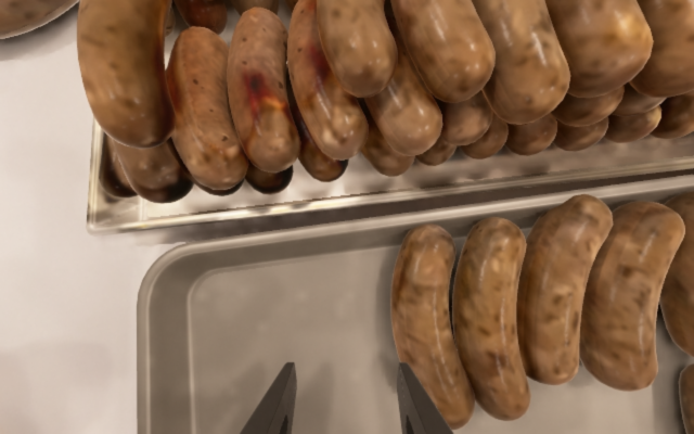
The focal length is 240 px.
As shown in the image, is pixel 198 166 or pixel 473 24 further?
pixel 198 166

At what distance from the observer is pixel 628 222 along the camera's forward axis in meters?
0.142

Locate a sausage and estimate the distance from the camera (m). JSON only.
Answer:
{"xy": [365, 32], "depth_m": 0.101}

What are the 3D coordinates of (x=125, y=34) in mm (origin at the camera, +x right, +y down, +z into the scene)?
(-99, -82, 108)

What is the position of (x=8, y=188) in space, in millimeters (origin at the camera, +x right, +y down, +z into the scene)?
(-253, -21, 179)

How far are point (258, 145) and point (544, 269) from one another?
0.564ft

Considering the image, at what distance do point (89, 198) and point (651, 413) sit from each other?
1.233ft

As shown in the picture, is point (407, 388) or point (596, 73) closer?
point (407, 388)

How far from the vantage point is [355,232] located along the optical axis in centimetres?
14.7

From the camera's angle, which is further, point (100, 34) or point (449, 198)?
point (449, 198)

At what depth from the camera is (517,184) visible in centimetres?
14.9

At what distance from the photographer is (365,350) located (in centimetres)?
15.7

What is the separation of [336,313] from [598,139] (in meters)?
0.201

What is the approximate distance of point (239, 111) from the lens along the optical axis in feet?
0.425

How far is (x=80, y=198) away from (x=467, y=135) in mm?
268

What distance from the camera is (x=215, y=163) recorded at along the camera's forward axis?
0.124 m

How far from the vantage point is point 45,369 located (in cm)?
16.0

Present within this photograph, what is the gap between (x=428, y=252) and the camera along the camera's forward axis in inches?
5.34
